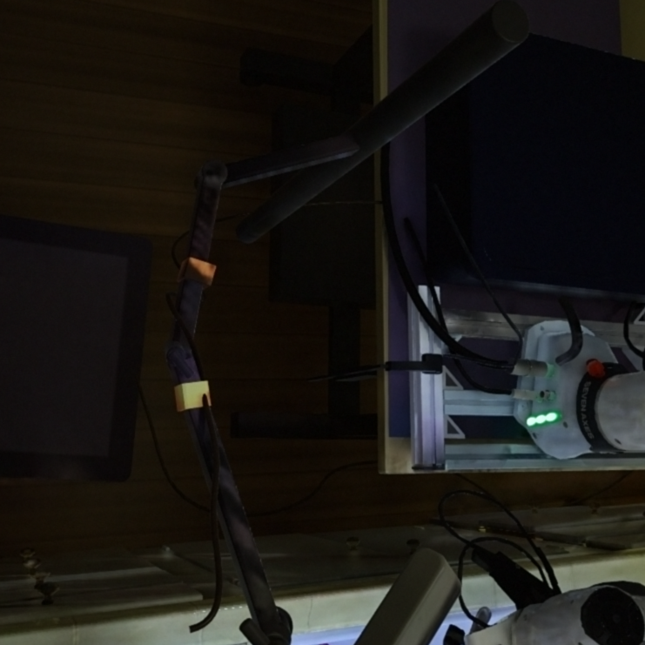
A string stretched from the spot at pixel (67, 129) to the spot at pixel (594, 432) would measure 1.51 m.
A string stretched from the spot at pixel (359, 188) to the spot at pixel (456, 268) would measure 0.93 m.
A string stretched from the spot at pixel (315, 606) to the spot at pixel (355, 358) would measure 1.02 m.
From where the picture was taken, the spot at pixel (408, 406) is about 1.24 m away.
The z-distance from the camera to the spot at pixel (359, 188) is 2.07 m.
